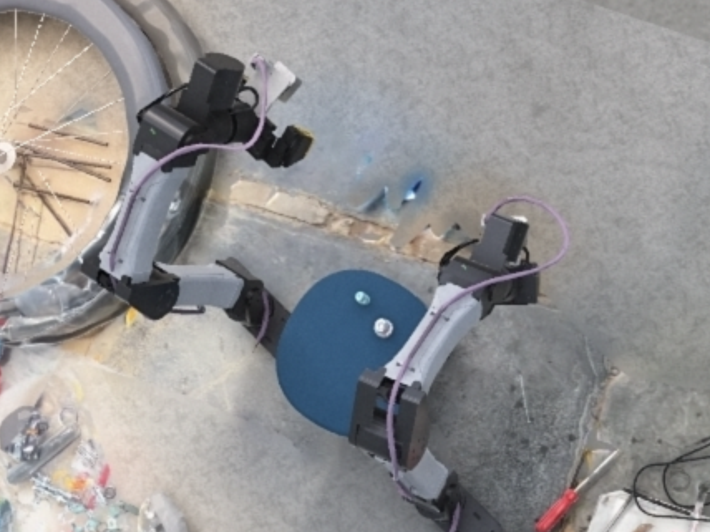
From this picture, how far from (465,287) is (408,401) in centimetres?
20.3

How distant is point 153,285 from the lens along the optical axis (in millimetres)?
2142

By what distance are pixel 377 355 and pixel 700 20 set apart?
0.74 meters

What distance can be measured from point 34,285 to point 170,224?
257mm

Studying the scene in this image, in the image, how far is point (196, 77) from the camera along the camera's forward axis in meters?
2.07

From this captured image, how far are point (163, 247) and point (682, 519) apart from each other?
0.97 meters

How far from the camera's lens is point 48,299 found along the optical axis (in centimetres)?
258.2

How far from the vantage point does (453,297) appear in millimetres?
2052

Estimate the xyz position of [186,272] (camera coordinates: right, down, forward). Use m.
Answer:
(-0.249, 0.010, 2.278)

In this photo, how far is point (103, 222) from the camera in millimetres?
2584

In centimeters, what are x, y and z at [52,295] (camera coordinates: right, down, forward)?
(-50.6, 5.1, 258.2)

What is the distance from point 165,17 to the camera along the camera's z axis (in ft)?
8.72

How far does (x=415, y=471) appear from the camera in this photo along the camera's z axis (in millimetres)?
2115

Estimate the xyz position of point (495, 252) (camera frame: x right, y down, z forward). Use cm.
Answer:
(19.8, -1.9, 213.8)

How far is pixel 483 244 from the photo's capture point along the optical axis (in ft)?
7.04

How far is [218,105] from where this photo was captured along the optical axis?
2095 mm
